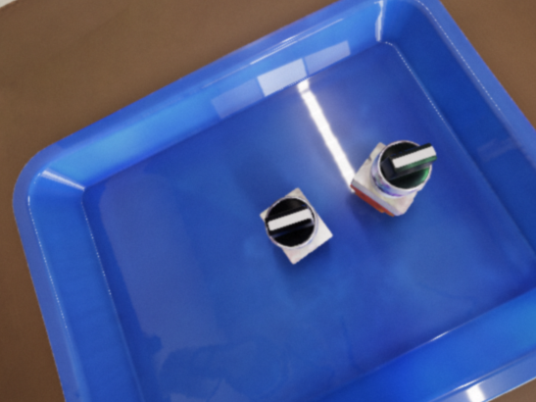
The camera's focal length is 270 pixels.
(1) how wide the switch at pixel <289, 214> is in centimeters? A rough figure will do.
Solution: I'd say 3 cm.
